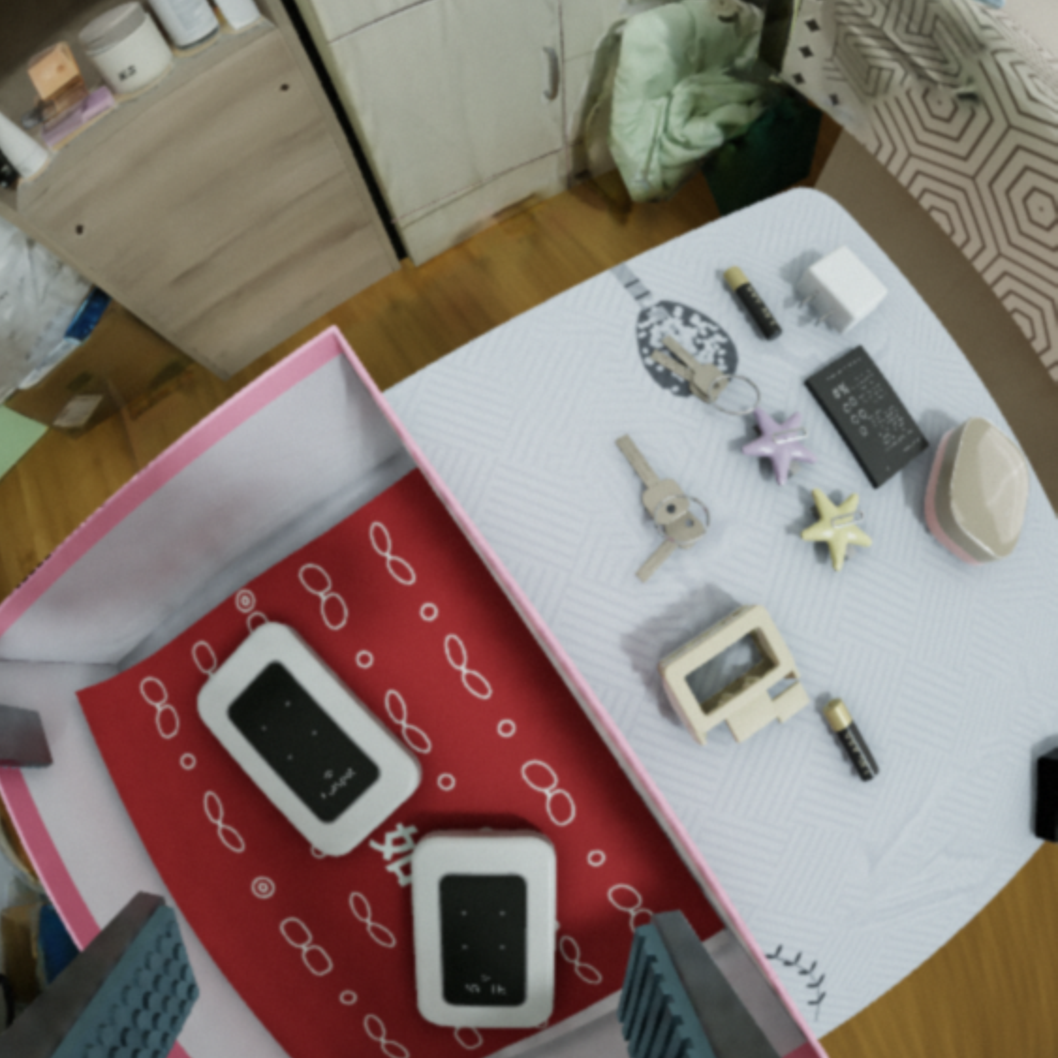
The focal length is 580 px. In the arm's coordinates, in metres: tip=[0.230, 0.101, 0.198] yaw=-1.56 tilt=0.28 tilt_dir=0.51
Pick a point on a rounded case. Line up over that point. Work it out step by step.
Rounded case: at (993, 470)
Going straight down, the gripper lands at: (484, 778)
Offset right in the image ≈ 0.258 m
Offset up in the image ≈ 0.125 m
Image right, in the arm's axes = (cos(yaw), sin(yaw)) = (cos(-1.56), sin(-1.56)) = (0.011, -1.000)
Image up, in the arm's axes = (-sin(yaw), cos(yaw)) = (1.000, 0.011)
Move = offset right × image right + offset up × image up = 0.258 × (0.011, -1.000) + 0.125 × (1.000, 0.011) = (0.128, -0.257) m
Goal = tip + move = (0.230, 0.101) + (0.128, -0.257) = (0.358, -0.156) m
Length of the move = √(0.128² + (-0.257)²) = 0.287 m
Already lined up (within 0.02 m)? 0.287 ≥ 0.02, so no
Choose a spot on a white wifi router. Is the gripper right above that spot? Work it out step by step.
White wifi router: at (350, 756)
Going straight down, the gripper lands at: (484, 778)
Offset right in the image ≈ -0.050 m
Offset up in the image ≈ 0.011 m
Image right, in the arm's axes = (cos(yaw), sin(yaw)) = (cos(-1.56), sin(-1.56)) = (0.011, -1.000)
Image up, in the arm's axes = (-sin(yaw), cos(yaw)) = (1.000, 0.011)
Move = offset right × image right + offset up × image up = -0.050 × (0.011, -1.000) + 0.011 × (1.000, 0.011) = (0.010, 0.050) m
Goal = tip + move = (0.230, 0.101) + (0.010, 0.050) = (0.240, 0.151) m
Length of the move = √(0.010² + 0.050²) = 0.051 m
Lined up (within 0.02 m)? 0.051 ≥ 0.02, so no
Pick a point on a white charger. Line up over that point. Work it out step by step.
White charger: at (825, 280)
Going straight down, the gripper lands at: (484, 778)
Offset right in the image ≈ 0.180 m
Offset up in the image ≈ 0.229 m
Image right, in the arm's axes = (cos(yaw), sin(yaw)) = (cos(-1.56), sin(-1.56)) = (0.011, -1.000)
Image up, in the arm's axes = (-sin(yaw), cos(yaw)) = (1.000, 0.011)
Move = offset right × image right + offset up × image up = 0.180 × (0.011, -1.000) + 0.229 × (1.000, 0.011) = (0.231, -0.177) m
Goal = tip + move = (0.230, 0.101) + (0.231, -0.177) = (0.461, -0.076) m
Length of the move = √(0.231² + (-0.177)²) = 0.291 m
Already lined up (within 0.02 m)? 0.291 ≥ 0.02, so no
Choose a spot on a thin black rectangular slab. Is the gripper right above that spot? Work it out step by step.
Thin black rectangular slab: at (891, 425)
Going straight down, the gripper lands at: (484, 778)
Offset right in the image ≈ 0.210 m
Offset up in the image ≈ 0.155 m
Image right, in the arm's axes = (cos(yaw), sin(yaw)) = (cos(-1.56), sin(-1.56)) = (0.011, -1.000)
Image up, in the arm's axes = (-sin(yaw), cos(yaw)) = (1.000, 0.011)
Move = offset right × image right + offset up × image up = 0.210 × (0.011, -1.000) + 0.155 × (1.000, 0.011) = (0.157, -0.208) m
Goal = tip + move = (0.230, 0.101) + (0.157, -0.208) = (0.387, -0.107) m
Length of the move = √(0.157² + (-0.208)²) = 0.261 m
Lined up (within 0.02 m)? 0.261 ≥ 0.02, so no
